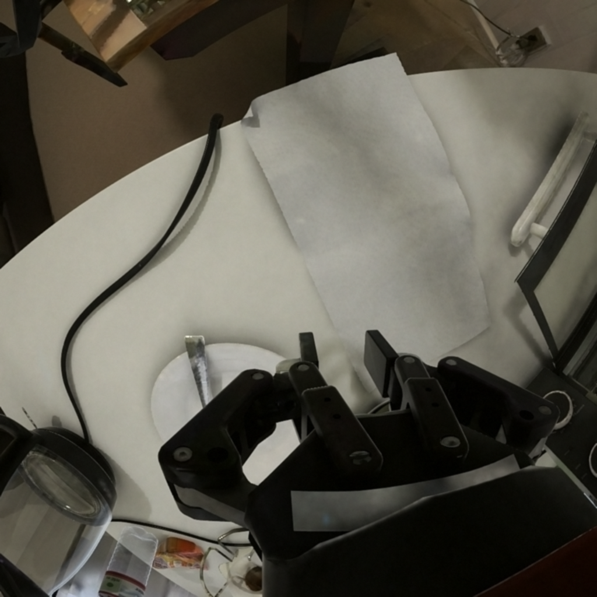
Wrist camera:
**I want to touch the point at (139, 227). How should I move, in my own frame?**
Left by 5.9 inches; up by 2.7 inches; forward by 3.5 inches.

**Give the horizontal offset in the image from the fingertips to the silver spoon at (201, 373).**
Left by 3.9 inches.

**How should I move — left/right, up/down — so the gripper aims at the water bottle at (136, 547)?**
Left by 10.2 inches; down by 14.3 inches.

**Distance from the end of the fingers to the white paper towel at (360, 178), please.**
5.4 inches.

**lateral delta fingertips to the point at (164, 12)**
Left by 5.6 inches.

**Estimate depth: the water bottle.**
11.7 inches.

**In the hand cam, gripper up or down to aim squarely at the silver spoon at (201, 373)?**
Down.

